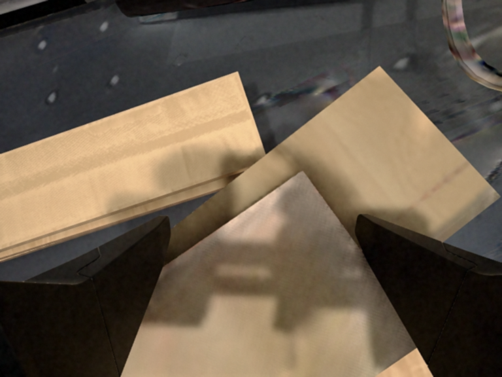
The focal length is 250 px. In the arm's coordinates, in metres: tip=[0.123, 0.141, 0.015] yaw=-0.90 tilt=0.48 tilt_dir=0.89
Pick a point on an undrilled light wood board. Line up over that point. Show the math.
Undrilled light wood board: at (182, 149)
Going straight down, the gripper lands at: (264, 223)
Offset right in the image ≈ -0.075 m
Offset up in the image ≈ 0.063 m
Image right, in the arm's axes = (cos(yaw), sin(yaw)) = (cos(-0.90), sin(-0.90)) = (0.622, -0.783)
Image up, in the arm's axes = (-sin(yaw), cos(yaw)) = (0.783, 0.622)
Move = offset right * image right + offset up * image up = -0.075 * (0.622, -0.783) + 0.063 * (0.783, 0.622) = (0.003, 0.098) m
Target = tip + move = (0.123, 0.141) + (0.003, 0.098) = (0.126, 0.239) m
Length of the move = sqrt(0.003^2 + 0.098^2) = 0.098 m
Already lined up (within 0.02 m)? 0.098 >= 0.02, so no
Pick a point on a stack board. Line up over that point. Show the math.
Stack board: at (22, 249)
Going straight down, the gripper lands at: (264, 223)
Offset right in the image ≈ -0.241 m
Offset up in the image ≈ -0.028 m
Image right, in the arm's axes = (cos(yaw), sin(yaw)) = (cos(-0.90), sin(-0.90)) = (0.622, -0.783)
Image up, in the arm's axes = (-sin(yaw), cos(yaw)) = (0.783, 0.622)
Move = offset right * image right + offset up * image up = -0.241 * (0.622, -0.783) + (-0.028) * (0.783, 0.622) = (-0.172, 0.171) m
Target = tip + move = (0.123, 0.141) + (-0.172, 0.171) = (-0.049, 0.312) m
Length of the move = sqrt((-0.172)^2 + 0.171^2) = 0.243 m
Already lined up (within 0.02 m)? 0.243 >= 0.02, so no
